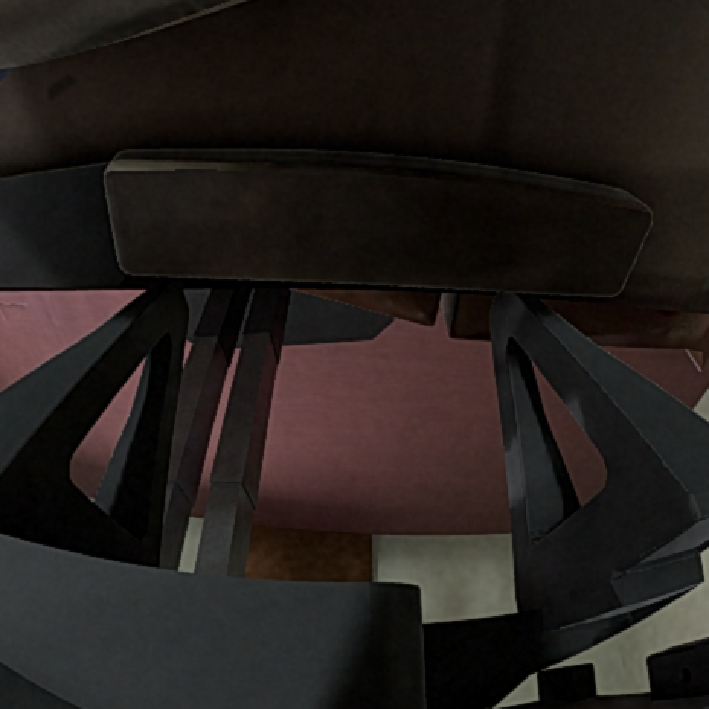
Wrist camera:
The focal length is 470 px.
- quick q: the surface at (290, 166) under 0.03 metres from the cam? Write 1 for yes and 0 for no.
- 0
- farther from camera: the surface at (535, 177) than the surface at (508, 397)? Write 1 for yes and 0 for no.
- 0
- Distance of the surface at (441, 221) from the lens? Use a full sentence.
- The camera sees the surface at (441, 221) at a depth of 0.086 metres.
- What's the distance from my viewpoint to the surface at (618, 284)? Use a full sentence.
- The estimated depth of the surface at (618, 284) from the camera is 0.096 metres.
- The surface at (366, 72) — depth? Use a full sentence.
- In this image, the depth of the surface at (366, 72) is roughly 0.079 metres.
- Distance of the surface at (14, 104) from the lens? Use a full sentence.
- The photo places the surface at (14, 104) at a depth of 0.077 metres.
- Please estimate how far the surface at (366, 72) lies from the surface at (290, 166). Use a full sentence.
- The Euclidean distance from the surface at (366, 72) to the surface at (290, 166) measures 0.025 metres.
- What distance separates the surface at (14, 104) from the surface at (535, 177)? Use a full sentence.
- Measured in 3D, the distance from the surface at (14, 104) to the surface at (535, 177) is 0.119 metres.
